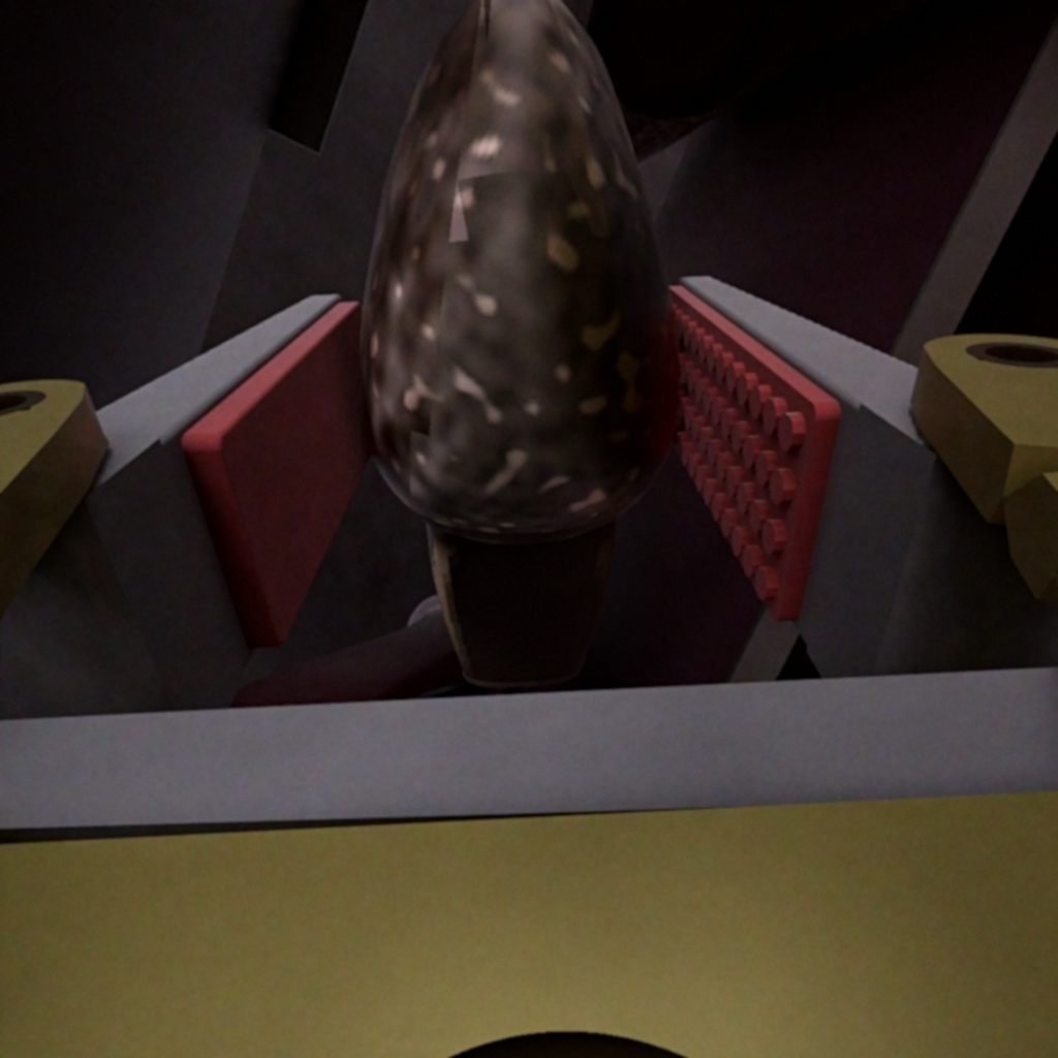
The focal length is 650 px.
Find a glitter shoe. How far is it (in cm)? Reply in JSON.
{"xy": [467, 359], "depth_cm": 6.9}
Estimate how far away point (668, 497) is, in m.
0.184
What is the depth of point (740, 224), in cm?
20.0
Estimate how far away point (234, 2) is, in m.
0.169
